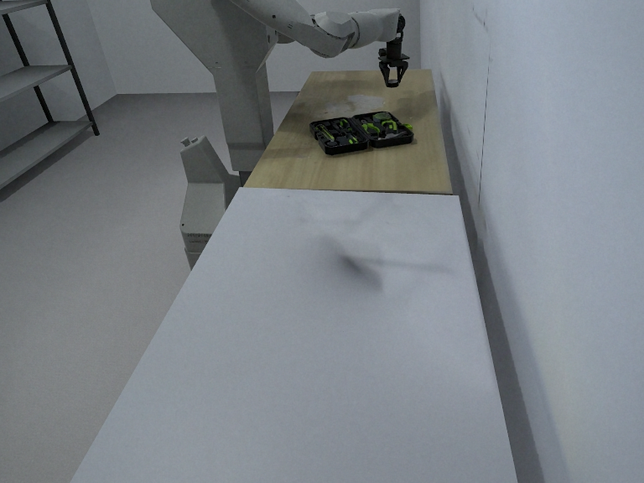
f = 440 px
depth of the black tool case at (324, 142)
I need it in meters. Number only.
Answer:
1.43
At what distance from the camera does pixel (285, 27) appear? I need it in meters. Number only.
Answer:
1.24
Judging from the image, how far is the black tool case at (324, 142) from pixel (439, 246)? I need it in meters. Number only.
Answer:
0.60
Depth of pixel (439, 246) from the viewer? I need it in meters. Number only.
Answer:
1.01
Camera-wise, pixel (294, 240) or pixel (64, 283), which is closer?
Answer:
pixel (294, 240)
